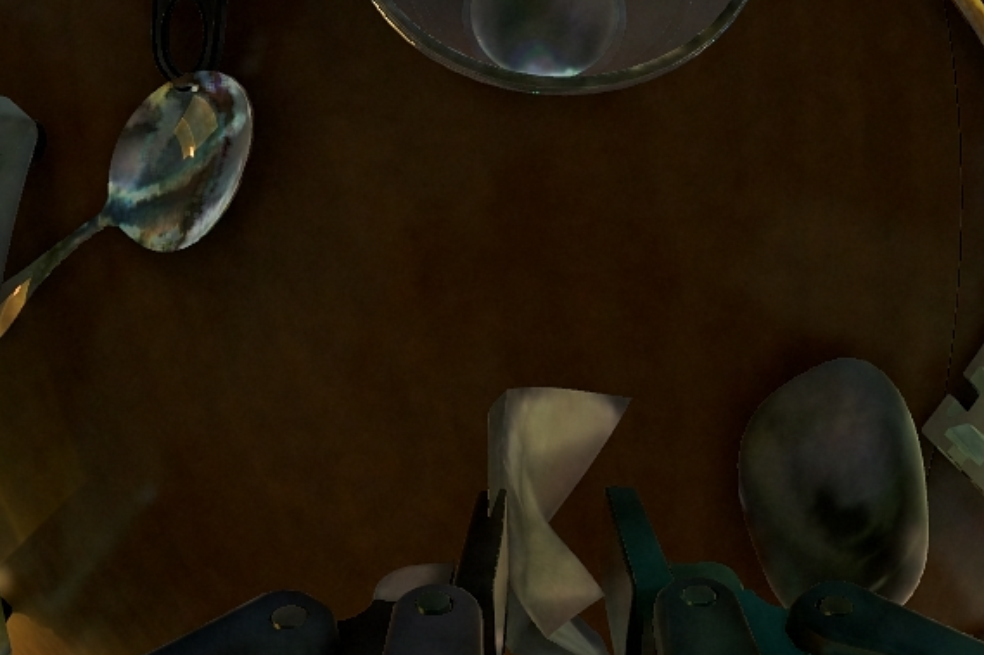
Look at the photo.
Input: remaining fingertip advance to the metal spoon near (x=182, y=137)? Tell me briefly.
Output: That'd be 0.017 m.
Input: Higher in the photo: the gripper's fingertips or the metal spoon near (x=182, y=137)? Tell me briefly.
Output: The metal spoon near (x=182, y=137) is higher in the photo.
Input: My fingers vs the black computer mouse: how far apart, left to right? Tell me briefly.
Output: 0.077 m to the right.
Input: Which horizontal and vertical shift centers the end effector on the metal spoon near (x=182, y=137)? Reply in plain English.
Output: Needs 0.096 m to the left and 0.092 m up to point at the metal spoon near (x=182, y=137).
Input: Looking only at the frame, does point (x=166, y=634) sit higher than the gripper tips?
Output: No.
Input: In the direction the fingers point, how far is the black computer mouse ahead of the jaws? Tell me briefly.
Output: 0.006 m from the fingertips.
